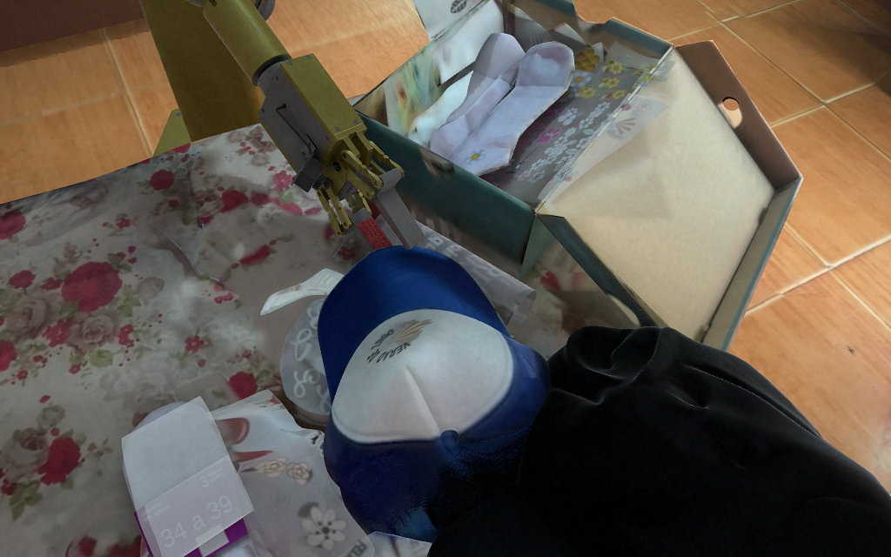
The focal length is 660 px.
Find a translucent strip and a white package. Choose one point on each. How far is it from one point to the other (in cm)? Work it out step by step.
Translucent strip: pixel (324, 285), depth: about 72.8 cm
White package: pixel (180, 478), depth: about 55.8 cm
Gap across the image: about 18.6 cm
Depth gap = 72.8 - 55.8 = 17.0 cm
Distance = sqrt(gap across the image^2 + depth gap^2) = sqrt(18.6^2 + 17.0^2) = 25.2 cm
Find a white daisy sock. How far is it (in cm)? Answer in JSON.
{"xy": [506, 59], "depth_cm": 86.4}
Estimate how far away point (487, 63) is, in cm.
87.0
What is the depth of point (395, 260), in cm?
64.5
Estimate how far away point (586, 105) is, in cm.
79.5
